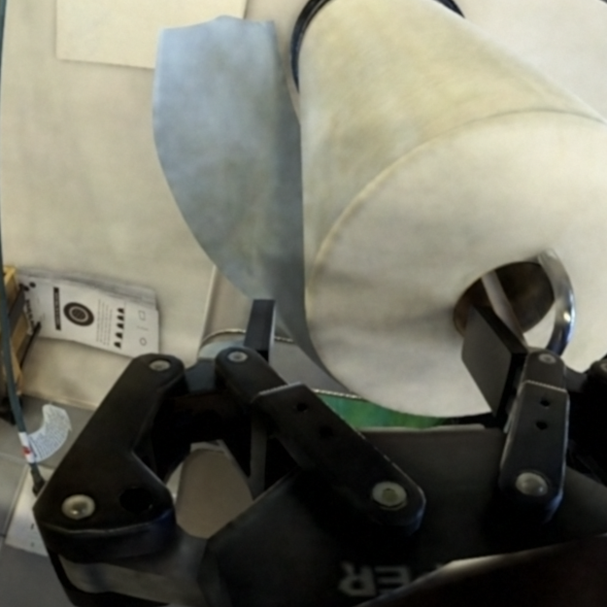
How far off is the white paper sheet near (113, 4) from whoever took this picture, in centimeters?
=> around 35.2 centimeters
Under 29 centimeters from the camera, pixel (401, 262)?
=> yes
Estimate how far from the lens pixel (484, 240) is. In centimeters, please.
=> around 14.5 centimeters
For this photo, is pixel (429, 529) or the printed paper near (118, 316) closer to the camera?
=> pixel (429, 529)
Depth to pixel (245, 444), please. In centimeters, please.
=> around 12.1 centimeters
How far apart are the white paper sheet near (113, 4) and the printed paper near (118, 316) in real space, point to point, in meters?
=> around 0.394 meters
